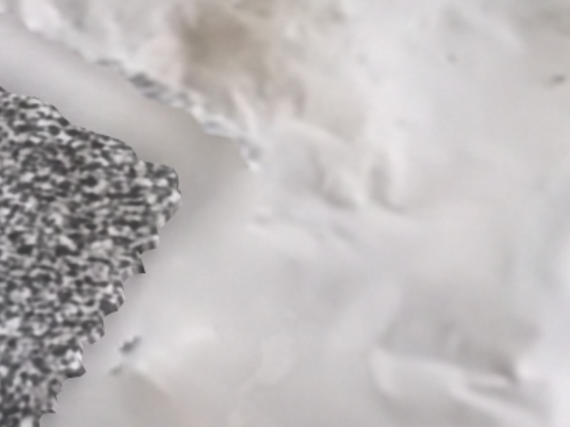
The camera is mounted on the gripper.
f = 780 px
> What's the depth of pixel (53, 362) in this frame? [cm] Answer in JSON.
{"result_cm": 13.7}
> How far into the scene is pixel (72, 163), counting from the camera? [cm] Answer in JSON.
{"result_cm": 15.3}
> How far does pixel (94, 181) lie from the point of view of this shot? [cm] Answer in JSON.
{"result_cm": 15.2}
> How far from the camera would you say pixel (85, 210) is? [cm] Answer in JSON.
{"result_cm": 14.9}
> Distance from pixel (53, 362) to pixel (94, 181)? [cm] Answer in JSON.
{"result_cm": 3.7}
